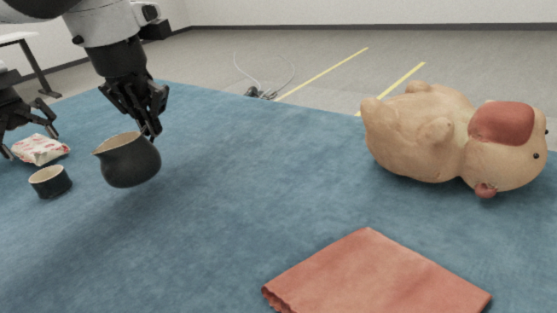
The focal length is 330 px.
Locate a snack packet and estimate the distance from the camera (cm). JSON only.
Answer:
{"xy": [39, 153], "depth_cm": 75.1}

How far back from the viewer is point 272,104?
0.830 m

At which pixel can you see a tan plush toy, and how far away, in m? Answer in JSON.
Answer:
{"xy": [428, 147], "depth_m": 0.423}

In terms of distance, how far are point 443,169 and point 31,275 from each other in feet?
1.865

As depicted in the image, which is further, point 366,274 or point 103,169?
point 103,169

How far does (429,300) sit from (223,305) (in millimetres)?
215

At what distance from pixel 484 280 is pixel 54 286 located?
50.9cm

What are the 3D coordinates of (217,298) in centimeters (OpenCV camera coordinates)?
(-6.8, 15.9, 37.7)

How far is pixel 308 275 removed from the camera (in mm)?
369

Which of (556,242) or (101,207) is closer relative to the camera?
(556,242)

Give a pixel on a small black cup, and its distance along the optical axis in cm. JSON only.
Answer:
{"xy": [57, 180], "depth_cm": 60.8}

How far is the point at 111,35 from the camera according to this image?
0.436m

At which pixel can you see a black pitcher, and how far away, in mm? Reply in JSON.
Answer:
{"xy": [119, 162], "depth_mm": 500}

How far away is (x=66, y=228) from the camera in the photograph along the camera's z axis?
21.03 inches

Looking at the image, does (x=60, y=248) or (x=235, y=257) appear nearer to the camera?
(x=235, y=257)

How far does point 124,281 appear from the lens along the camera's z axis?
1.381ft

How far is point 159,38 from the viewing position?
0.510 meters

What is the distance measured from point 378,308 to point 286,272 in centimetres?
10.4

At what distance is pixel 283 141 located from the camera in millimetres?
659

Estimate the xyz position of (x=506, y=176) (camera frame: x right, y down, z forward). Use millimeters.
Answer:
(281, 23, 396)

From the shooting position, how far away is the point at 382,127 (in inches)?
17.42
